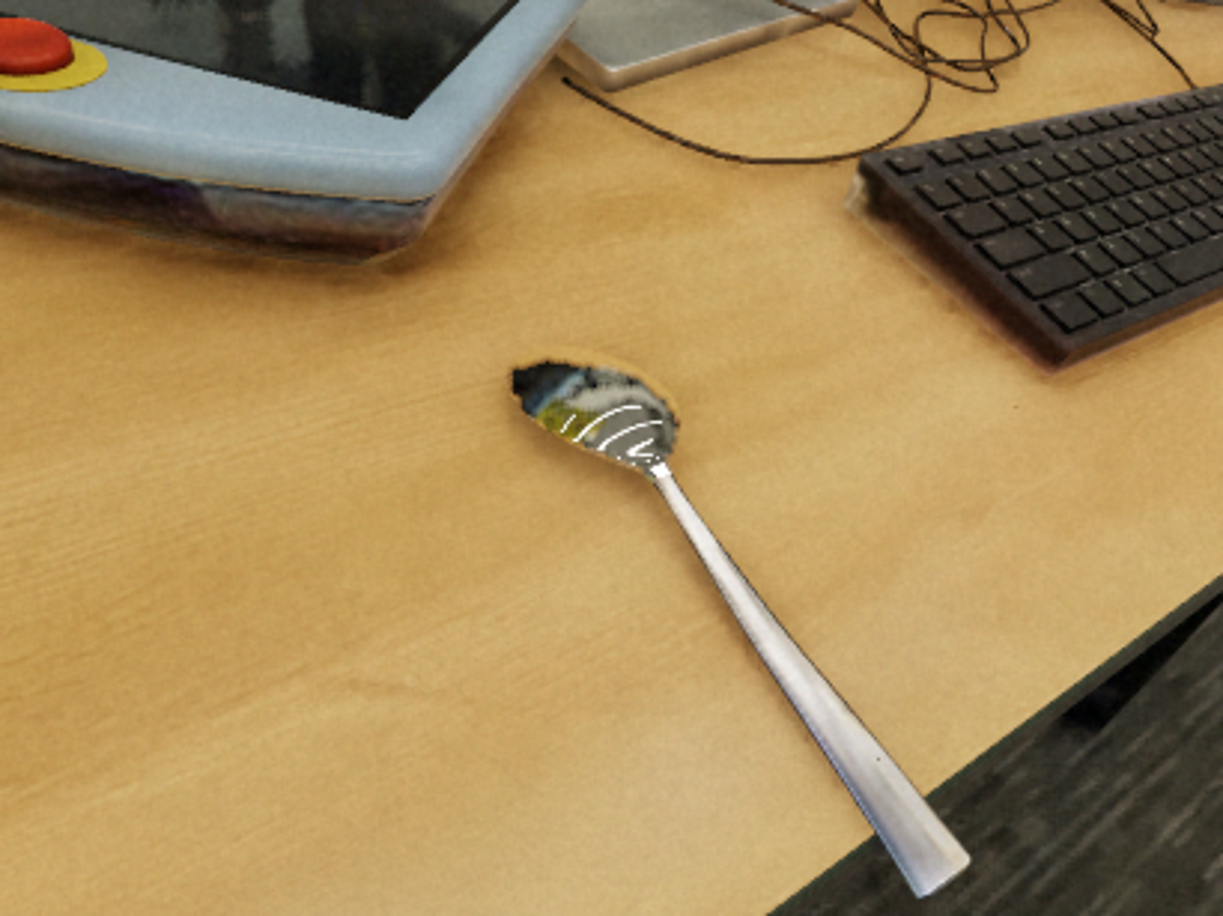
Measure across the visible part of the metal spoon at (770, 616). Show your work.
Actual span ≈ 18.7 cm
Edges: (549, 344), (969, 862)
Span in the image = √((969 - 549)² + (862 - 344)²) = 667 px
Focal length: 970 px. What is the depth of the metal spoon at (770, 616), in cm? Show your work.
Distance = focal length · actual span / span in the image = 970 · 18.7 / 667 = 27.2 cm
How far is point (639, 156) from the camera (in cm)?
41.4
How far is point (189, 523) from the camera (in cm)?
24.3
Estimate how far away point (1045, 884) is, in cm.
100.5
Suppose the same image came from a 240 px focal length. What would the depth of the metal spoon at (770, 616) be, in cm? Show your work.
Distance = focal length · actual span / span in the image = 240 · 18.7 / 667 = 6.7 cm
